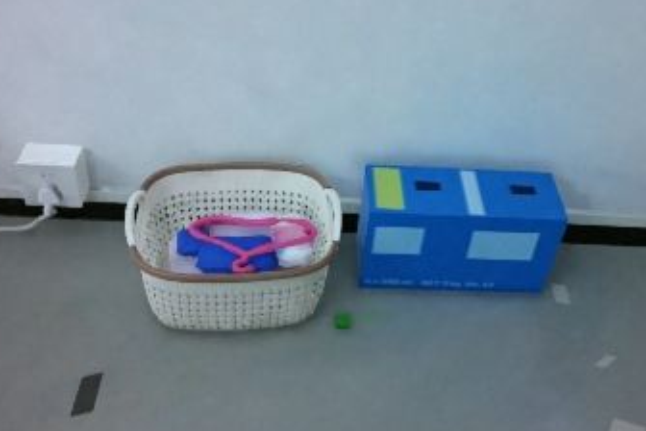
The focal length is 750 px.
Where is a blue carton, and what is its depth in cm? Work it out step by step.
Location: (420, 253)
Opposite edges: (358, 225), (563, 235)
Span in the image = √((563 − 358)² + (235 − 225)²) = 205 px
Actual span ≈ 31.8 cm
Depth = focal length × actual span ÷ span in the image = 750 × 31.8 ÷ 205 = 116.3 cm
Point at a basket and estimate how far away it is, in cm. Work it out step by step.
Location: (181, 318)
Opposite edges: (128, 246), (338, 246)
Span in the image = 338 − 128 = 210 px
Actual span ≈ 28.9 cm
Depth = focal length × actual span ÷ span in the image = 750 × 28.9 ÷ 210 = 103.2 cm
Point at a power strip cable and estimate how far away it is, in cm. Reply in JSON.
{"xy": [52, 195], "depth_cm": 115.5}
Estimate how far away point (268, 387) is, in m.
1.060
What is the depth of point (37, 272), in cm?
117.6
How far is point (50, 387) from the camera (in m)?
1.025
